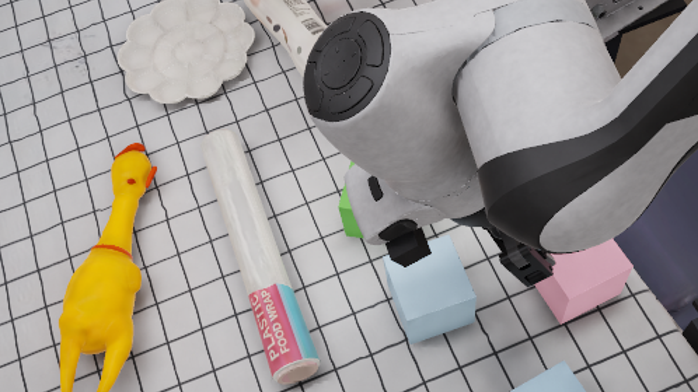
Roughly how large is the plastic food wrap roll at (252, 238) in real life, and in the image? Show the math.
Real span ≈ 29.6 cm
Edges: (216, 130), (299, 380)
Apparent span = √((299 − 216)² + (380 − 130)²) = 263 px
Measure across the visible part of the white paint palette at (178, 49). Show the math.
Real span ≈ 18.0 cm
Edges: (117, 60), (255, 37)
Apparent span = √((255 − 117)² + (60 − 37)²) = 140 px
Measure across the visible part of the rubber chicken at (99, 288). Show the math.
Real span ≈ 6.8 cm
Edges: (67, 284), (134, 294)
Apparent span = √((134 − 67)² + (294 − 284)²) = 68 px
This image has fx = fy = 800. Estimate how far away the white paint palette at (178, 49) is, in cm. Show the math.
Depth = focal length × real span ÷ apparent span = 800 × 18.0 ÷ 140 = 102.9 cm
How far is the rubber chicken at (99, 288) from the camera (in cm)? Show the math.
Depth = focal length × real span ÷ apparent span = 800 × 6.8 ÷ 68 = 80.0 cm
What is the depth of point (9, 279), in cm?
89.4
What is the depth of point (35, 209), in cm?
93.6
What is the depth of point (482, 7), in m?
0.463
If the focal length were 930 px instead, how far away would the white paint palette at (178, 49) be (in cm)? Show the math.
Depth = focal length × real span ÷ apparent span = 930 × 18.0 ÷ 140 = 119.6 cm
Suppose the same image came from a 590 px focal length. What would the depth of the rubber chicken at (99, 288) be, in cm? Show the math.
Depth = focal length × real span ÷ apparent span = 590 × 6.8 ÷ 68 = 59.0 cm
